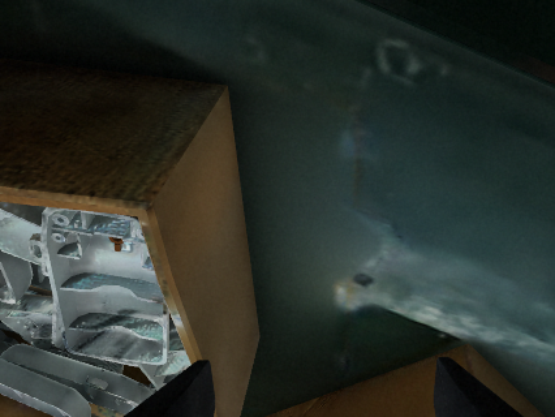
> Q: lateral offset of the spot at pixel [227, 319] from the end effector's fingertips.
Around 0.042 meters to the left.
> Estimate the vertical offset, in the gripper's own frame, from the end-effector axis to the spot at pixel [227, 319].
It's 0.037 meters down.
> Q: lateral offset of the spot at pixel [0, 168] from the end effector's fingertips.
Around 0.086 meters to the left.
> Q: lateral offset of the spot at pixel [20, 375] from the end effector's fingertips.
Around 0.156 meters to the left.
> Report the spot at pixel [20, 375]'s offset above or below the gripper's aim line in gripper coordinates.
It's 0.086 meters down.
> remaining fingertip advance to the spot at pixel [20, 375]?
Around 0.096 meters forward.
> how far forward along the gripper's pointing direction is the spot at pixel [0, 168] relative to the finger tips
Around 0.030 meters to go.
